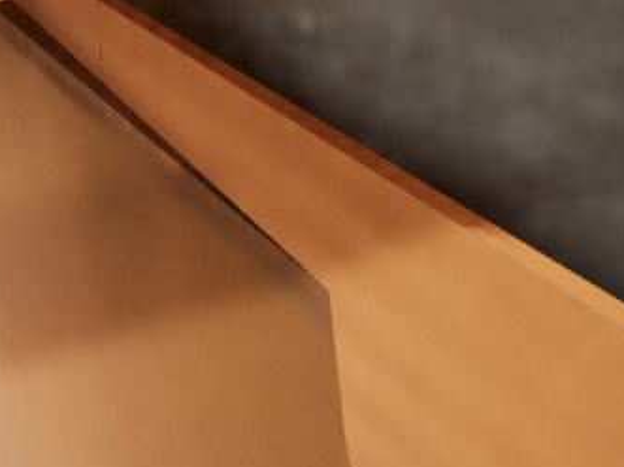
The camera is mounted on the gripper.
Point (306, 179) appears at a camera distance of 14.5 cm.
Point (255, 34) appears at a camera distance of 18.4 cm.
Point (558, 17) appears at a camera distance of 13.5 cm.
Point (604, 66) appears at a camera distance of 13.2 cm.
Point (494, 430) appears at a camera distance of 12.6 cm.
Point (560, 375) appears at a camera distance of 11.6 cm.
